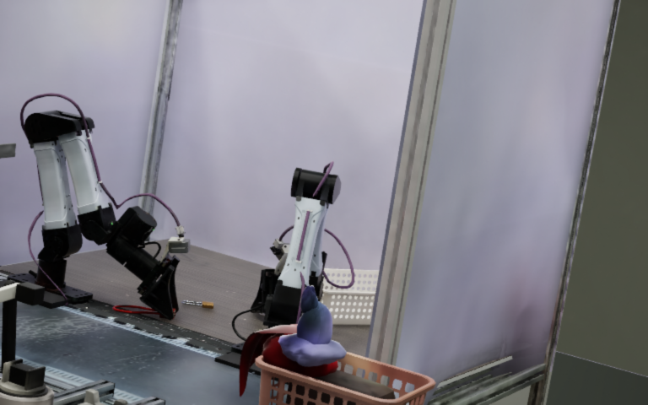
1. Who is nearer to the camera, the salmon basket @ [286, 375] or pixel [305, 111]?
The salmon basket @ [286, 375]
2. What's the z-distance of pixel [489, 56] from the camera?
10.2 ft
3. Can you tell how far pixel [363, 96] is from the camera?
13.3 ft
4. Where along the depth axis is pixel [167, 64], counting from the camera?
14.1 ft
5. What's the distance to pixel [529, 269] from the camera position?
11.9 ft
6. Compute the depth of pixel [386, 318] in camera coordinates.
9.4 ft
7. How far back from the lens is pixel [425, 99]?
9.2 ft
